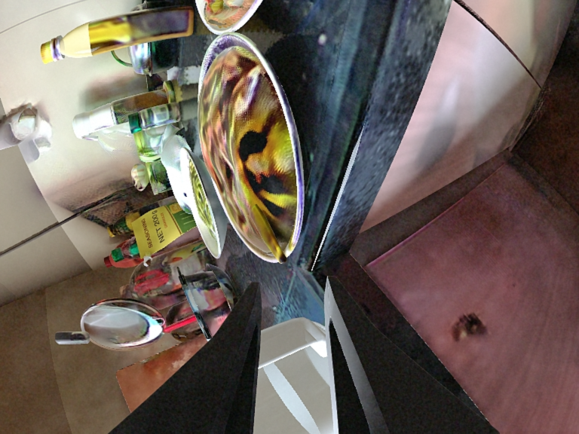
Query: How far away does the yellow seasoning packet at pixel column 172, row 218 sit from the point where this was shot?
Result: Close to 57.1 centimetres.
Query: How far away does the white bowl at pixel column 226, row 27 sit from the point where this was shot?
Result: Close to 13.8 centimetres.
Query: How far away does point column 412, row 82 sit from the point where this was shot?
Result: Close to 10.7 centimetres.
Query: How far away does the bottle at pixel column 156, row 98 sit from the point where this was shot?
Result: Close to 46.3 centimetres.
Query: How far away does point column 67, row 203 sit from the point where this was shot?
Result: Close to 54.6 centimetres.
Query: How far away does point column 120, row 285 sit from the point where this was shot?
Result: Close to 74.1 centimetres.
